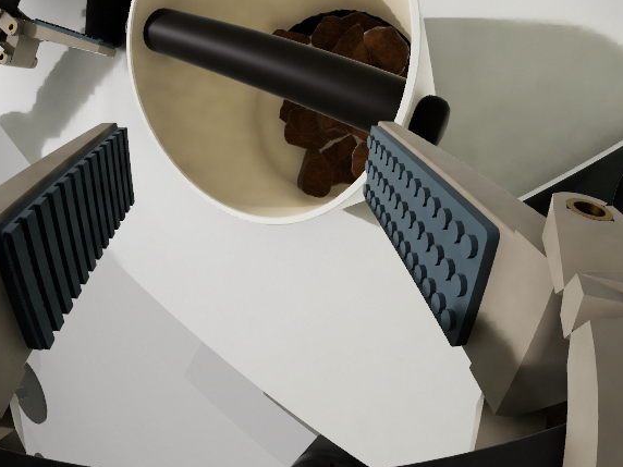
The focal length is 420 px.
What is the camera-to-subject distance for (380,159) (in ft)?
0.284

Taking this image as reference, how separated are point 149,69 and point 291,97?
0.306 ft

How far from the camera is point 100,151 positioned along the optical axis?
0.070 metres

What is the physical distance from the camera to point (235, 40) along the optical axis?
6.43 inches

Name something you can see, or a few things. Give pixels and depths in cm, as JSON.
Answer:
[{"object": "cream knock box", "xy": [183, 21], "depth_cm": 17.5}]

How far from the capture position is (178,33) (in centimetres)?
17.5

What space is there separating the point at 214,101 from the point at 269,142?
0.170ft

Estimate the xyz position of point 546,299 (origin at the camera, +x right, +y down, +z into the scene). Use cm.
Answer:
(2.5, 0.7, 3.9)

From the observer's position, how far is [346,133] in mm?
257

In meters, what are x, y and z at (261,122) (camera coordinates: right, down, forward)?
(-0.035, -0.079, 0.286)

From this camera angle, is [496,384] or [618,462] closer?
[618,462]

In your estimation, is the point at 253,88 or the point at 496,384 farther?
the point at 253,88

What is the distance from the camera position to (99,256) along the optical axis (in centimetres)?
7.1

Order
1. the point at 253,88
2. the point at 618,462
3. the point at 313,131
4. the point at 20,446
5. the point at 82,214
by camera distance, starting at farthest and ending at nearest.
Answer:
the point at 253,88, the point at 313,131, the point at 82,214, the point at 20,446, the point at 618,462

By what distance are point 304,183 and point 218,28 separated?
0.114m

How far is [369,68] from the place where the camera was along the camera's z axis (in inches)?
5.81

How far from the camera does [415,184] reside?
6.7cm

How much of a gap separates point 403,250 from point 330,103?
0.094 metres
